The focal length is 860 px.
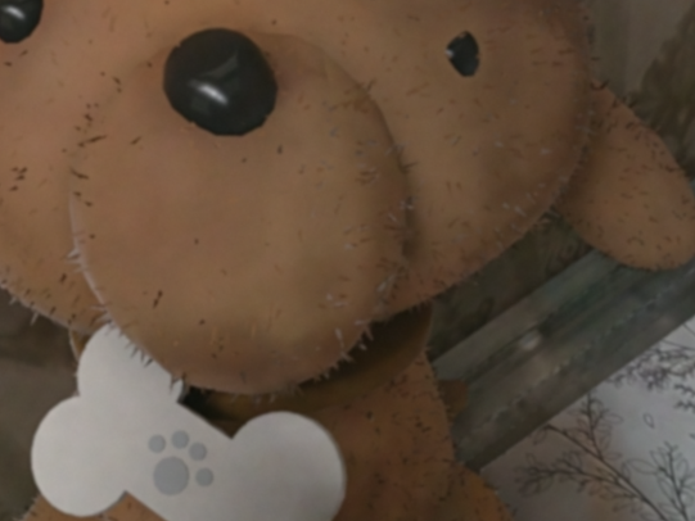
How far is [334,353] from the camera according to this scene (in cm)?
14.1

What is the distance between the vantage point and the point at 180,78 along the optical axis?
0.411ft

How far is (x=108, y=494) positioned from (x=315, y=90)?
8.0 cm

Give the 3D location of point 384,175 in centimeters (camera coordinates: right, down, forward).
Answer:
(0.6, -1.4, 14.1)

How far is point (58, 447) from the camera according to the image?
6.13 inches

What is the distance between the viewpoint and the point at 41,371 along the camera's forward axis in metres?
0.283

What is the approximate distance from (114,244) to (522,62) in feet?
0.263

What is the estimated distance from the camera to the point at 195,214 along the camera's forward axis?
0.123 metres

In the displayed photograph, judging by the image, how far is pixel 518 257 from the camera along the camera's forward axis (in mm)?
406

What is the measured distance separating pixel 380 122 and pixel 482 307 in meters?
0.278

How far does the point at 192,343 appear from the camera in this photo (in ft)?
0.422

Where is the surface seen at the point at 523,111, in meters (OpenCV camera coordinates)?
(0.032, -0.027, 0.161)

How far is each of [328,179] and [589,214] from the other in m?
0.106

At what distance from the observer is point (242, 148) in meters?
0.126

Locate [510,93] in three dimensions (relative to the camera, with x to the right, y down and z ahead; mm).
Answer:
(29, -30, 157)

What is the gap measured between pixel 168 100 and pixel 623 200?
0.126 m

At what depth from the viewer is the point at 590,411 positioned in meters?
0.314
